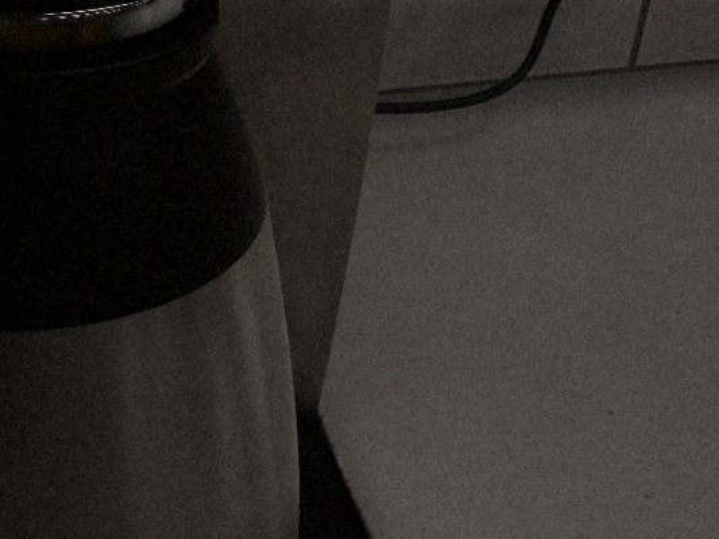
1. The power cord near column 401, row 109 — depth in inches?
Depth: 24.7 in.
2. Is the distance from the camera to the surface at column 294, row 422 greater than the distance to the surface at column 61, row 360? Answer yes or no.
Yes.
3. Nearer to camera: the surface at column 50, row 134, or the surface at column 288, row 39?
The surface at column 50, row 134 is closer.
